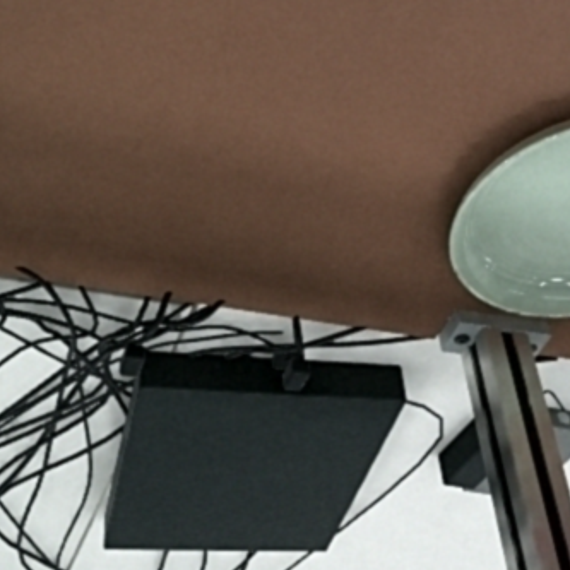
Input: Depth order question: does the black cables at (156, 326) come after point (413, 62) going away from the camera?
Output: yes
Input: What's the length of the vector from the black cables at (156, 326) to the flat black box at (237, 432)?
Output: about 147 millimetres
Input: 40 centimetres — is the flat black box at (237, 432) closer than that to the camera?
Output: no
